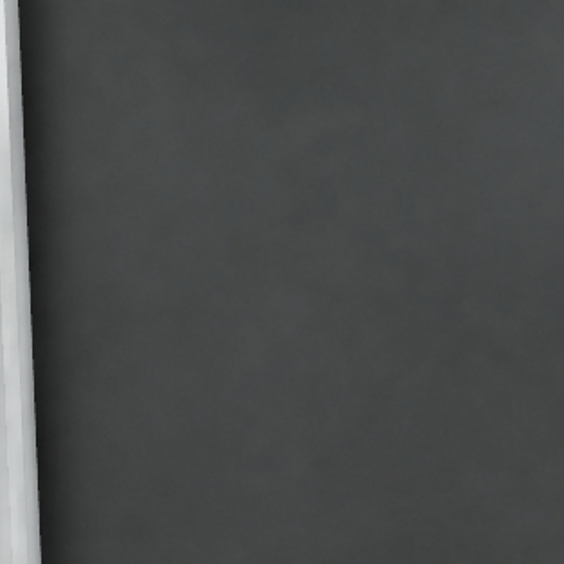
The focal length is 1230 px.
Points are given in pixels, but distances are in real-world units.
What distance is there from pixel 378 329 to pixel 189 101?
4.7cm

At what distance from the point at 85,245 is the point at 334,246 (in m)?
0.040

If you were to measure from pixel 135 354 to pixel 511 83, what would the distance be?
0.074 m

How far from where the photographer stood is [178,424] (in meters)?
0.205

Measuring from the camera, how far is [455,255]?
196 mm

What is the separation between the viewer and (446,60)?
0.190m

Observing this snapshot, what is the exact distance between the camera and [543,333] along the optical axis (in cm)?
19.7

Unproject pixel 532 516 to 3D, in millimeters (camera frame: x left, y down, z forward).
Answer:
(-41, 39, 204)

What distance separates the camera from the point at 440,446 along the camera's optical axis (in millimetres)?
203

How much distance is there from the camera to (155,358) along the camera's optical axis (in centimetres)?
20.4

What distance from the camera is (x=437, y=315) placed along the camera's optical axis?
19.8 cm

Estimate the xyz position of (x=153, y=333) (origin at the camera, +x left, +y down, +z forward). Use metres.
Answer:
(0.021, 0.008, 0.203)

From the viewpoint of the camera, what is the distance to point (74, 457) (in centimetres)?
20.8

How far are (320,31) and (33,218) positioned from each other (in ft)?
0.179

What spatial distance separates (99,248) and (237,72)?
0.036m

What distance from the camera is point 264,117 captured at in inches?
7.65

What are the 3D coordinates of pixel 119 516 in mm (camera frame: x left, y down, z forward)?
(26, 38, 209)
